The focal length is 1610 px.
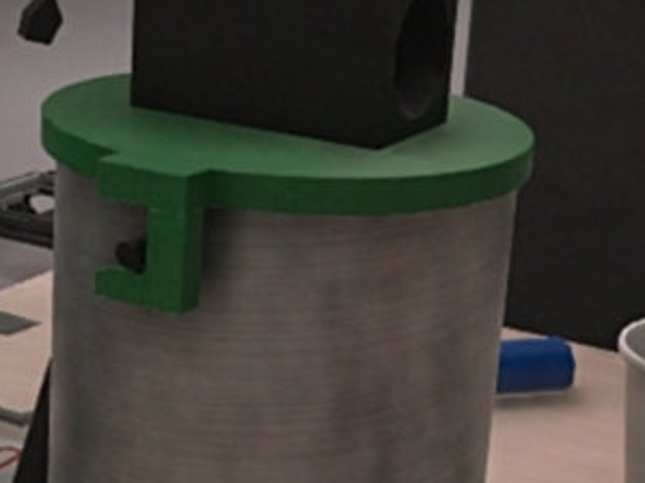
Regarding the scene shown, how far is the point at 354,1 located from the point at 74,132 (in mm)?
66

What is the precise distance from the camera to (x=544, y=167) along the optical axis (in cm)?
80.8

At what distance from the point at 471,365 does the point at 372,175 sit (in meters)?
0.059

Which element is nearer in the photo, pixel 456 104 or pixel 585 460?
pixel 456 104

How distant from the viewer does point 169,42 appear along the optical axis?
362 mm

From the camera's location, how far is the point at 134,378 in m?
0.346

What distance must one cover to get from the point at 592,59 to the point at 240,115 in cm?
45.6

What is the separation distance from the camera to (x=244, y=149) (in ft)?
1.108

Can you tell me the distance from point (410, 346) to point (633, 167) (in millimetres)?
468

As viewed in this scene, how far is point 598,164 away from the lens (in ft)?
2.609

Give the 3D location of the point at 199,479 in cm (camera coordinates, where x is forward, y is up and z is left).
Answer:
(34.5, -5.1, 2.6)

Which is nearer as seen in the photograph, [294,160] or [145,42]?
[294,160]

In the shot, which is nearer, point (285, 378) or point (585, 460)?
point (285, 378)

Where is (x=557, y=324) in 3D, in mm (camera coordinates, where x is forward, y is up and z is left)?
(824, -43, -121)

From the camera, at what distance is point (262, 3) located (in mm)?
349

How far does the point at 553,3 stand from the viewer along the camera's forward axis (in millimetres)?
787

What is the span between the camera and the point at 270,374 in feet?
1.102
